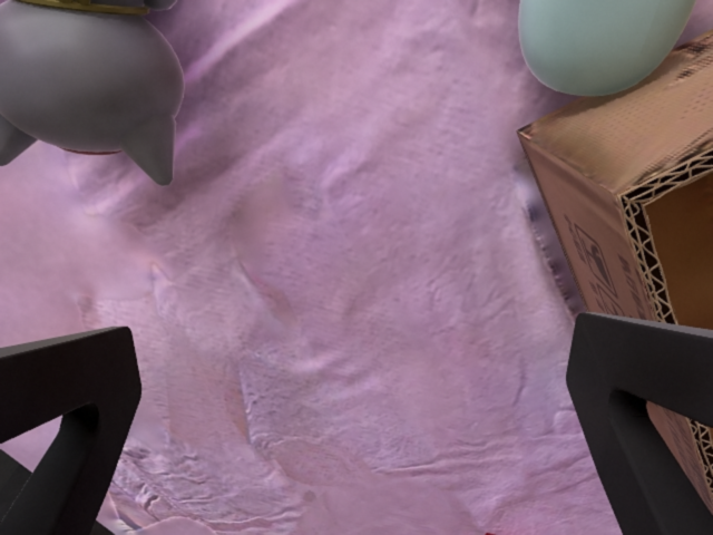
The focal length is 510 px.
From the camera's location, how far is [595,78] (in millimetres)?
148

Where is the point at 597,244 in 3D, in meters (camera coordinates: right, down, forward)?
(0.067, -0.006, 0.142)

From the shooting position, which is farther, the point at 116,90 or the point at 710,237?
the point at 710,237

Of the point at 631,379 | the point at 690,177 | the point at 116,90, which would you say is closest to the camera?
the point at 631,379

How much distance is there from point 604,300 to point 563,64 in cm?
7.6

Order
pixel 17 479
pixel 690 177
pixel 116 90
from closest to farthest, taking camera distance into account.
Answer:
pixel 690 177
pixel 116 90
pixel 17 479

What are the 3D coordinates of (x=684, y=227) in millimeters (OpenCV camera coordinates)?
(119, -14, 186)

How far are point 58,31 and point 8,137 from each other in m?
0.04

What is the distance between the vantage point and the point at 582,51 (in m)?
0.14

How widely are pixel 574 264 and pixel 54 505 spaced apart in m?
0.17

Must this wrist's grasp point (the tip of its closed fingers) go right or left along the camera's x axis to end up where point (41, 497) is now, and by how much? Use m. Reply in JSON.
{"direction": "left", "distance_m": 0.042}

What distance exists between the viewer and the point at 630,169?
0.375ft

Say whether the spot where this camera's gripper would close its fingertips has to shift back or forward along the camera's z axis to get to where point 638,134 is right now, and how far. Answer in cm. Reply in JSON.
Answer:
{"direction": "forward", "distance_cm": 3.6}

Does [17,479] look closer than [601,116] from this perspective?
No

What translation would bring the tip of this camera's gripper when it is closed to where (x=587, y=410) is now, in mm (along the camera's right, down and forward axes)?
(38, 8, -8)

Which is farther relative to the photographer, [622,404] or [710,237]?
[710,237]

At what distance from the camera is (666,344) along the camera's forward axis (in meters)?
0.06

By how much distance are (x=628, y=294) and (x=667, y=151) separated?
40 mm

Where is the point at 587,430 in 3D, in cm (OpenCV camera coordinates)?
(3.8, 2.6, 8.3)

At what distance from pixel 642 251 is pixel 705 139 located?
26mm

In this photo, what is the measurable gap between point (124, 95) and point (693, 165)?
0.14 metres

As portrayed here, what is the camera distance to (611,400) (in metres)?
0.08

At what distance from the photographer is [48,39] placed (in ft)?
0.41

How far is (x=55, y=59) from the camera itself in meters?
0.13

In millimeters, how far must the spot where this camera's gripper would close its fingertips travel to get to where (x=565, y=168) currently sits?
84

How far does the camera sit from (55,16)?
0.417ft

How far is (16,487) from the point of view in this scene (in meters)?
0.43
